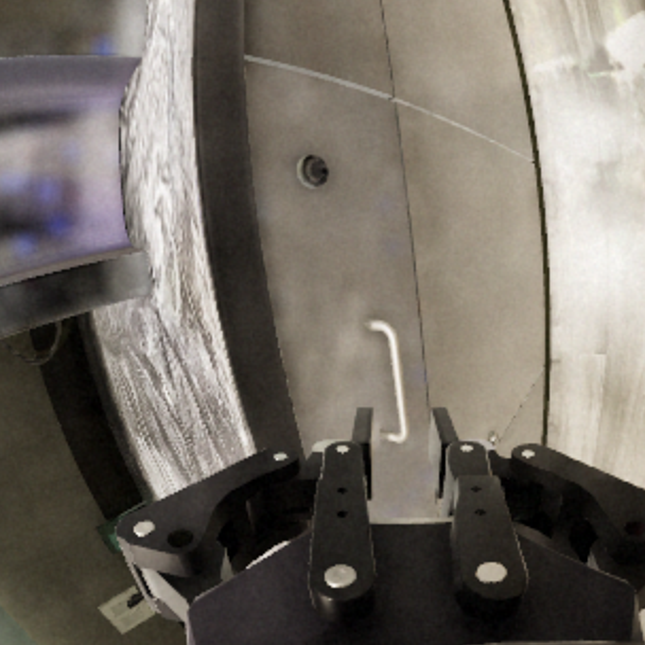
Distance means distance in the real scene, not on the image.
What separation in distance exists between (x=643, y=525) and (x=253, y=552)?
9.9 cm

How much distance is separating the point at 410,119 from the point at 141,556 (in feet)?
1.231

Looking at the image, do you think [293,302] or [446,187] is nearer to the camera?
[293,302]

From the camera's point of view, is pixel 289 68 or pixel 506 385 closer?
pixel 289 68

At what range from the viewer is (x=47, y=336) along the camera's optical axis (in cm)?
58.1

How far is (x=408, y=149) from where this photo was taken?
32.1 cm

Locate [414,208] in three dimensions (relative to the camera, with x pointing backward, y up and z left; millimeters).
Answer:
(-333, 106, -84)

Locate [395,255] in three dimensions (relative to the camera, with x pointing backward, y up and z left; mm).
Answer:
(-316, 58, -62)

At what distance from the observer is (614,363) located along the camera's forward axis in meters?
0.685

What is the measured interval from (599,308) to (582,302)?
0.044 m

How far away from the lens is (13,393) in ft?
1.786

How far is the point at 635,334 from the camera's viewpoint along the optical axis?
2.082 feet

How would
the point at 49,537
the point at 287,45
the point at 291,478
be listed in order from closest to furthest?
1. the point at 291,478
2. the point at 287,45
3. the point at 49,537

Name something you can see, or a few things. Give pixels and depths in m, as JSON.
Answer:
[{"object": "cupboard", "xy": [486, 283], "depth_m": 0.475}]

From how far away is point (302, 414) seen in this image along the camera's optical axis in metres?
0.247

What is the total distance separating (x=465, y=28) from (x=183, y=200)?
20.93 inches

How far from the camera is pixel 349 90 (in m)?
0.259

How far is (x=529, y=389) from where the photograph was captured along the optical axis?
69.3cm
